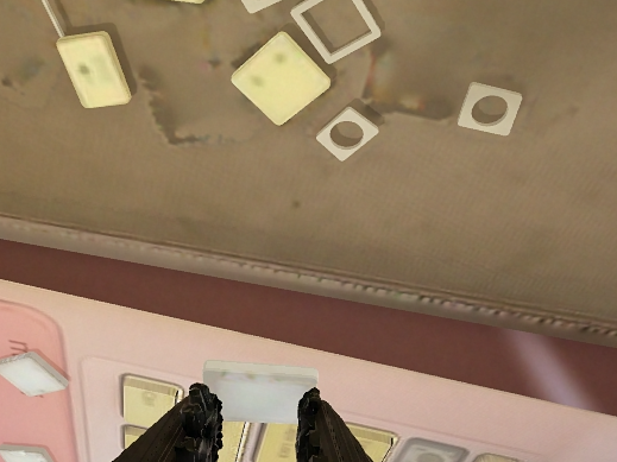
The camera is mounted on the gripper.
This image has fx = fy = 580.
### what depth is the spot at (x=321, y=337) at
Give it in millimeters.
137mm

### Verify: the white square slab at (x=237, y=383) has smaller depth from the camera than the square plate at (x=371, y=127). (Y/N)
Y

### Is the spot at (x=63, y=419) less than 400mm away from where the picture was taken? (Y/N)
Y

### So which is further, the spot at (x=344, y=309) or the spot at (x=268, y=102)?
the spot at (x=344, y=309)

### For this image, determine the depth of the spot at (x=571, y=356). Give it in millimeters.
151mm

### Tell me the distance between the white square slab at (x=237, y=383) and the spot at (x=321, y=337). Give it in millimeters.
52mm

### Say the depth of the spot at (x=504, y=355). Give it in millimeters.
146mm

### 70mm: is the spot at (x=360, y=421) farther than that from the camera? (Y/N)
Y

